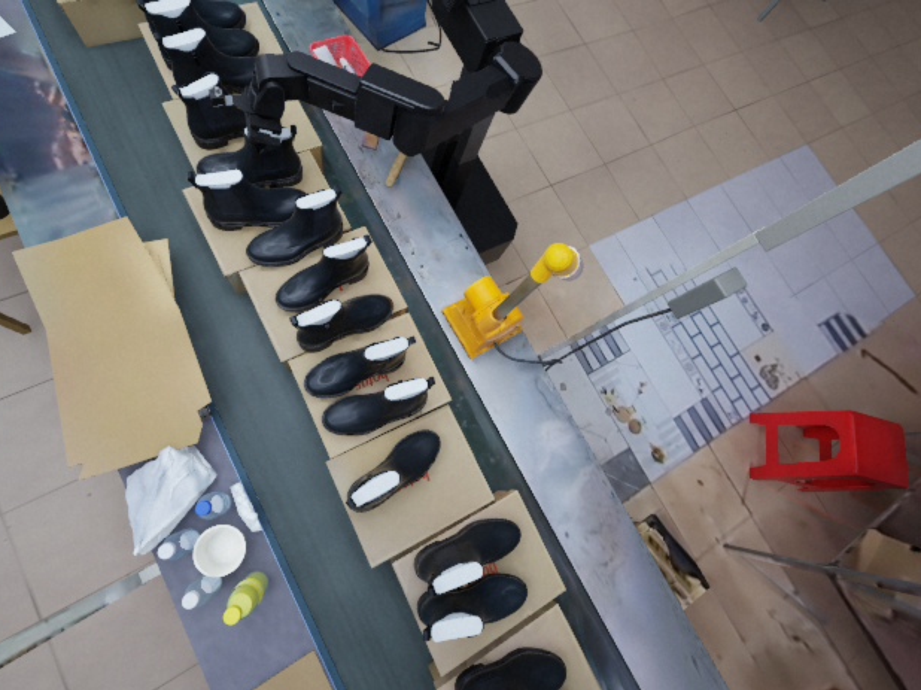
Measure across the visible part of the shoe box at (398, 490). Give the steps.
True size ≈ 32.4 cm
Opposite edges: (348, 514), (473, 456)
Size in the image = √((473 − 348)² + (514 − 456)²) = 138 px
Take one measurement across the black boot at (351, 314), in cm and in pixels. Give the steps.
True size ≈ 24.9 cm
Opposite edges: (296, 336), (390, 299)
Size in the image = √((390 − 296)² + (336 − 299)²) = 101 px
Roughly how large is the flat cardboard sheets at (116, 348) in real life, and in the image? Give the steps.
True size ≈ 58.3 cm
Opposite edges: (85, 231), (146, 458)
Size in the image = √((146 − 85)² + (458 − 231)²) = 235 px
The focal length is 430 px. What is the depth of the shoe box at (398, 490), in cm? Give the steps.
Distance = focal length × true size ÷ size in the image = 430 × 32.4 ÷ 138 = 101.0 cm
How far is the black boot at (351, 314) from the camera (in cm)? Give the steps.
Distance = focal length × true size ÷ size in the image = 430 × 24.9 ÷ 101 = 106.0 cm
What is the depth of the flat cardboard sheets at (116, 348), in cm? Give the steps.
Distance = focal length × true size ÷ size in the image = 430 × 58.3 ÷ 235 = 106.7 cm
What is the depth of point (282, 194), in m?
1.067
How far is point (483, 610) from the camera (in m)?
0.879
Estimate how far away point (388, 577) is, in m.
1.070
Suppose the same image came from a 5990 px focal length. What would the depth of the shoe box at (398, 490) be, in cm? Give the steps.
Distance = focal length × true size ÷ size in the image = 5990 × 32.4 ÷ 138 = 1406.3 cm
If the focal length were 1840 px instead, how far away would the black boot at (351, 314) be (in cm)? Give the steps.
Distance = focal length × true size ÷ size in the image = 1840 × 24.9 ÷ 101 = 453.6 cm
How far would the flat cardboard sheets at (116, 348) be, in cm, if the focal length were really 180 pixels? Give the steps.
Distance = focal length × true size ÷ size in the image = 180 × 58.3 ÷ 235 = 44.7 cm
